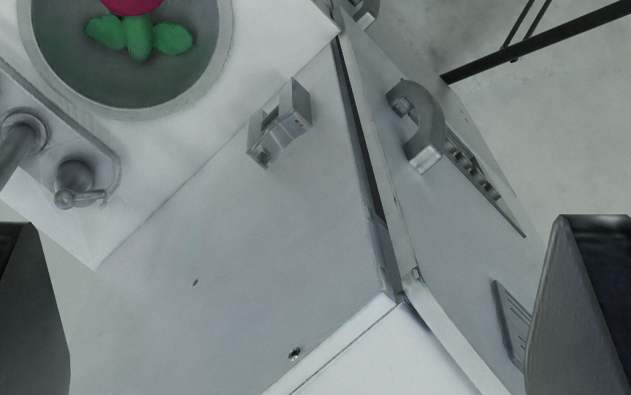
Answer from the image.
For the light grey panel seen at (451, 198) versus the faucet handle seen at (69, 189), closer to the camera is the light grey panel.
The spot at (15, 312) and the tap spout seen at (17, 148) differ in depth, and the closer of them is the spot at (15, 312).
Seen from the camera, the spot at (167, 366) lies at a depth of 486 mm.
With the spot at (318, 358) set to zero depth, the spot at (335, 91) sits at 232 mm.
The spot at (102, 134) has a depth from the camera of 730 mm.
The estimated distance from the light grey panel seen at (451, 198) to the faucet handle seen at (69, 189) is 309 mm.
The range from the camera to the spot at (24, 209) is 755 mm.
